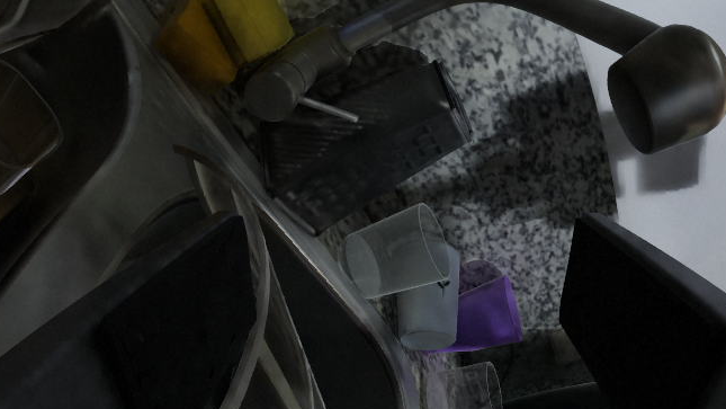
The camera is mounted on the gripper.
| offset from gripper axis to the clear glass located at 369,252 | left: 1 inch and down: 4 inches |
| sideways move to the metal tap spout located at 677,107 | right: 4 inches |
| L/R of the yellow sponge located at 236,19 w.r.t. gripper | left |
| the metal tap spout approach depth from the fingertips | 3 inches |
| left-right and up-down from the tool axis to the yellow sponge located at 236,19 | left: 5 inches and up: 4 inches |
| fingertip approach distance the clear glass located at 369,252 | 12 inches |
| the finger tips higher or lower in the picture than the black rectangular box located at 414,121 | lower |
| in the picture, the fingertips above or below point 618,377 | above |
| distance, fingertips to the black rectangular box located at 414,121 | 10 inches |
